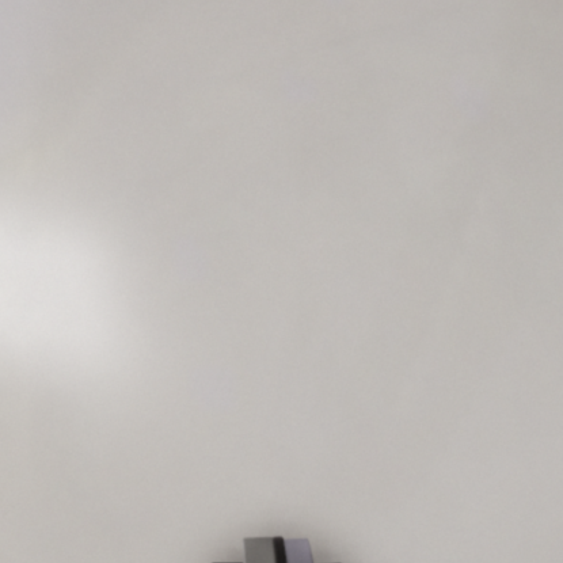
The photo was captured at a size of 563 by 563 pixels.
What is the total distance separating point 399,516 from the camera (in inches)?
3.61

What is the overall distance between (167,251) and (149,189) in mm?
23

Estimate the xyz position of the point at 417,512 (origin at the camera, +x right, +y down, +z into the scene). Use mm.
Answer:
(26, 44, 91)

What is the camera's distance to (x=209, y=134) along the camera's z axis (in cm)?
14.9

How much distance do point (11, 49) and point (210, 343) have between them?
18.8cm

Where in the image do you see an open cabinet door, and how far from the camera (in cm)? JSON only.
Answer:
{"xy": [155, 221], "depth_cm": 13.7}

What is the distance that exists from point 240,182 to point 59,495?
0.09 m

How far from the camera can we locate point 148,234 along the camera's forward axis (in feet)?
0.44

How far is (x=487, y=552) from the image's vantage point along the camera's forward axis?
8.5cm

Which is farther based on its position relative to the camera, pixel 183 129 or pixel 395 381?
pixel 183 129

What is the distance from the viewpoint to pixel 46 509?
0.339 feet

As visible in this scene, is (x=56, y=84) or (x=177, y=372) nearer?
(x=177, y=372)

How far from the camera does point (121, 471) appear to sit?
0.346 feet

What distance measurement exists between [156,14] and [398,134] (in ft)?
0.40

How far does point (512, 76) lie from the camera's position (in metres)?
0.14

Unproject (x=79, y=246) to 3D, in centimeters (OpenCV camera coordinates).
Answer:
(-5.6, -0.9, 13.8)

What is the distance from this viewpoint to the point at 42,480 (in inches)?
4.20
